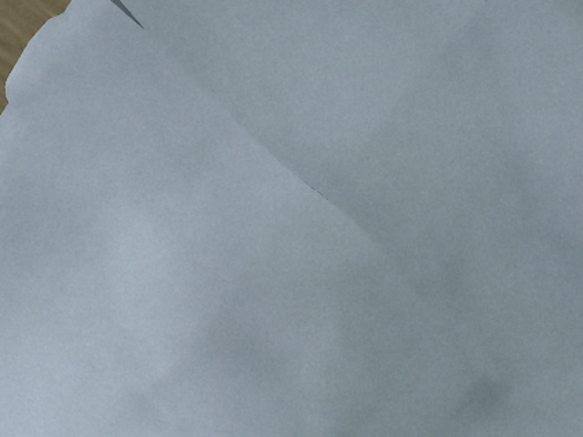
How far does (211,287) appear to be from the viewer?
15.3cm

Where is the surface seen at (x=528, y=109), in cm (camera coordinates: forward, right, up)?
(15.7, 5.4, 2.4)

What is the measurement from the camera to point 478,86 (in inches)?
6.22

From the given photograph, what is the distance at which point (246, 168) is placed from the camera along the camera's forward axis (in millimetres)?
162

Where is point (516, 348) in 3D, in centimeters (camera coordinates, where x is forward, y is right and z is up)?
(16.5, 5.7, -3.3)

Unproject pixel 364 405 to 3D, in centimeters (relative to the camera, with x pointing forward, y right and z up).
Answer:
(14.6, 1.6, -4.2)

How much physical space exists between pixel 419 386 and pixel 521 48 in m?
0.079

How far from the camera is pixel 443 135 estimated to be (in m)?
0.157

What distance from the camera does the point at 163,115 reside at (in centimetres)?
16.7

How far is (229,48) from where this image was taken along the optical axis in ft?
0.541

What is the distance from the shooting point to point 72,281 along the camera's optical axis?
0.579 ft

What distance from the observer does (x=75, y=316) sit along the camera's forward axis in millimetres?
174

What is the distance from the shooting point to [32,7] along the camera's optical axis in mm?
303
